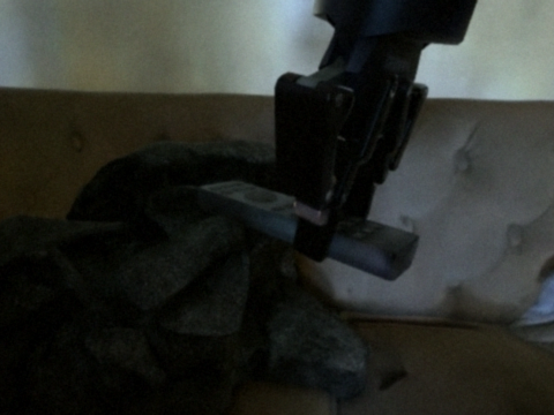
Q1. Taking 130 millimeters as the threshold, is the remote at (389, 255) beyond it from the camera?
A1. Yes.

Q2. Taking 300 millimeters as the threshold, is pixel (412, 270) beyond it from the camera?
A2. Yes.

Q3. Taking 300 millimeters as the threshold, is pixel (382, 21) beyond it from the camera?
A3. No.

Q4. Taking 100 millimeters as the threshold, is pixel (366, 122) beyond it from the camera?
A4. Yes.

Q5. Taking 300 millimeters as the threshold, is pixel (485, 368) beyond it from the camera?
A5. Yes.

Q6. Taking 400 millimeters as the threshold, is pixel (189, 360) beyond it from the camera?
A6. No.

